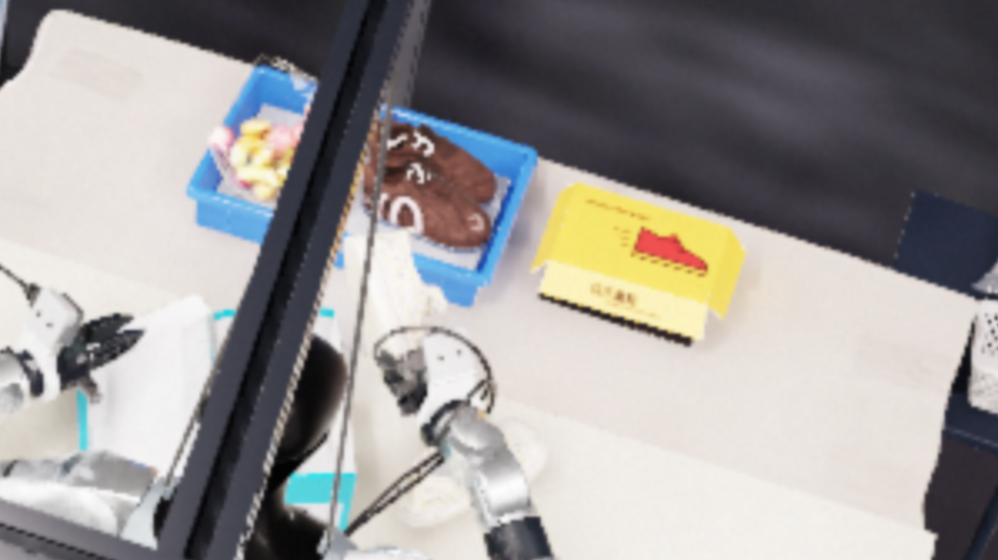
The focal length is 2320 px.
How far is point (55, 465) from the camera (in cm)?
207.9
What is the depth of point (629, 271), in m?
2.722
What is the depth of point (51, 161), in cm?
277.3
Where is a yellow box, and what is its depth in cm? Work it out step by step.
Location: (615, 278)
Opposite edges: (544, 233), (730, 294)
Apparent size = √((730 - 544)² + (294 - 233)²) = 196 px
Real size ≈ 23.4 cm
Depth = focal length × real size / apparent size = 2320 × 23.4 / 196 = 277.0 cm
